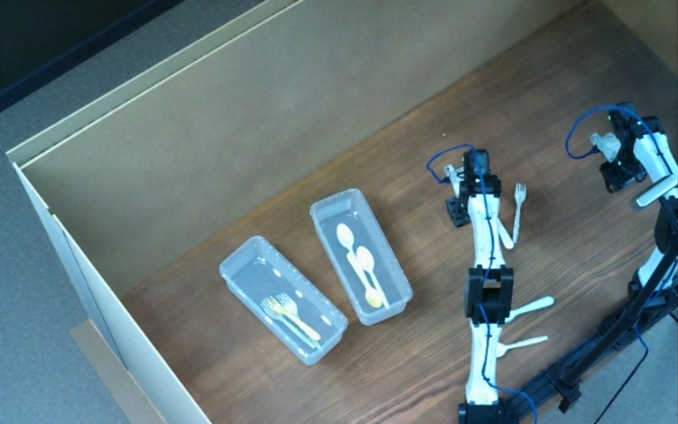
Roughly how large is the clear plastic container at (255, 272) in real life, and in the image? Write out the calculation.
Real size ≈ 32.3 cm
Opposite edges: (234, 251), (332, 348)
Size in pixels = √((332 − 234)² + (348 − 251)²) = 138 px
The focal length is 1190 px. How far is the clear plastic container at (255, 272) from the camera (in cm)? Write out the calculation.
Depth = focal length × real size / size in pixels = 1190 × 32.3 / 138 = 278.5 cm
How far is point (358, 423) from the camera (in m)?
2.701
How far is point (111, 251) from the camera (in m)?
2.621
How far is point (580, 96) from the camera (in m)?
3.087
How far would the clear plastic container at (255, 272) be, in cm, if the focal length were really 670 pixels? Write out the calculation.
Depth = focal length × real size / size in pixels = 670 × 32.3 / 138 = 156.8 cm
